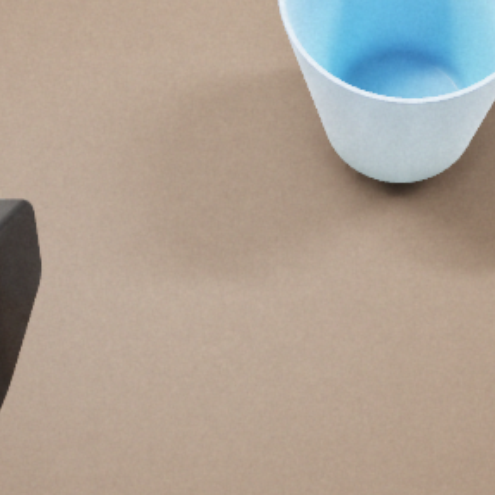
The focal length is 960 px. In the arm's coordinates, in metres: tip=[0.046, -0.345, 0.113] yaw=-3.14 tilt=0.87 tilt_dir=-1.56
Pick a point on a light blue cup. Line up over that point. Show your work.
Light blue cup: at (416, 45)
Where the gripper would land: (373, 466)
Error right in the picture ≈ 0.017 m
Error up in the picture ≈ 0.147 m
Picture right, in the arm's axes = (cos(yaw), sin(yaw)) = (cos(-3.14), sin(-3.14)) = (-1.000, -0.002)
Picture up, in the arm's axes = (-sin(yaw), cos(yaw)) = (0.002, -1.000)
Move = error right × picture right + error up × picture up = 0.017 × (-1.000, -0.002) + 0.147 × (0.002, -1.000) = (-0.017, -0.147) m
New position = tip + move = (0.046, -0.345) + (-0.017, -0.147) = (0.029, -0.492) m
Distance to move = √((-0.017)² + (-0.147)²) = 0.148 m
Lined up to begin with (within 0.02 m)? 0.148 ≥ 0.02, so no
